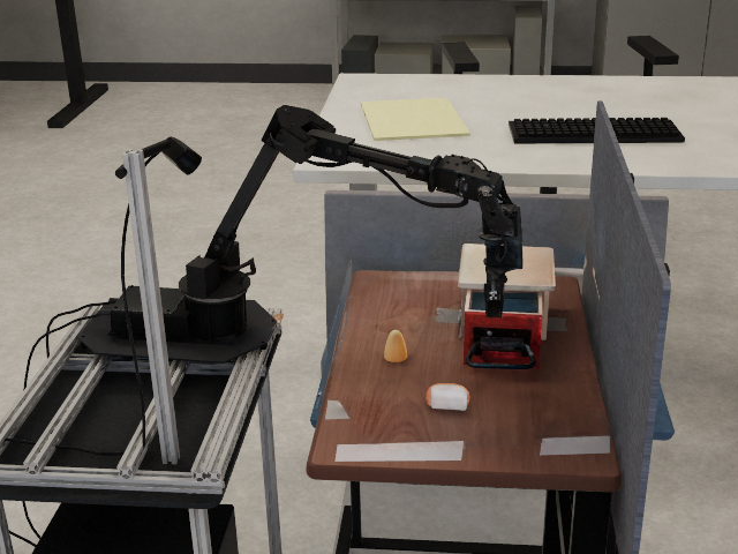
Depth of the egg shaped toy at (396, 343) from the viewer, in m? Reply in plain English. I'd say 1.5 metres.
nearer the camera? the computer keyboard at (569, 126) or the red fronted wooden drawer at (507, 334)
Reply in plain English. The red fronted wooden drawer, I think.
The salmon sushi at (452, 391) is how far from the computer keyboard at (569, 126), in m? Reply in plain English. Looks like 1.0 metres.
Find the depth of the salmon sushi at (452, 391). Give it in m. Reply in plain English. 1.4 metres from the camera.
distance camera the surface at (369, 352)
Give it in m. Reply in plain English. 1.5 metres, roughly.
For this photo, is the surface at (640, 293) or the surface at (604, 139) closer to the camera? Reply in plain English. The surface at (640, 293), it seems.
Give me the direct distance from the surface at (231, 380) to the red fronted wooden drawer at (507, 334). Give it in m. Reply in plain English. Around 0.4 metres.
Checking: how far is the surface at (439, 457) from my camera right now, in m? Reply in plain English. About 1.3 metres.
